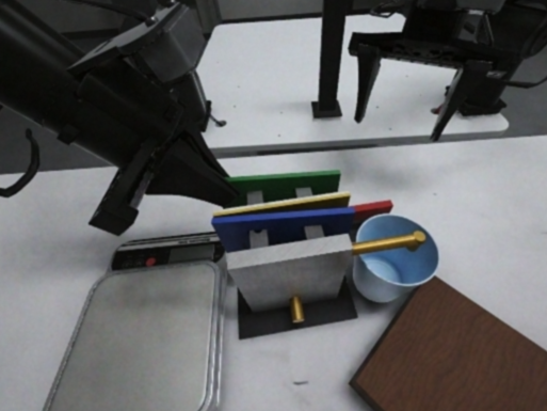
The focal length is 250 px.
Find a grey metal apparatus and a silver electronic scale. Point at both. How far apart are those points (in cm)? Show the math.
Grey metal apparatus: at (285, 271), depth ~ 20.0 cm
Silver electronic scale: at (147, 337), depth ~ 23.5 cm
Offset across the image ~ 15.1 cm
Depth offset = 23.5 - 20.0 = 3.5 cm
Distance = sqrt(offset across the image**2 + depth offset**2) = sqrt(15.1**2 + 3.5**2) = 15.5 cm
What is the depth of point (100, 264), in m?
0.33
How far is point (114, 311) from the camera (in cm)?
25.2
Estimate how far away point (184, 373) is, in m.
0.22
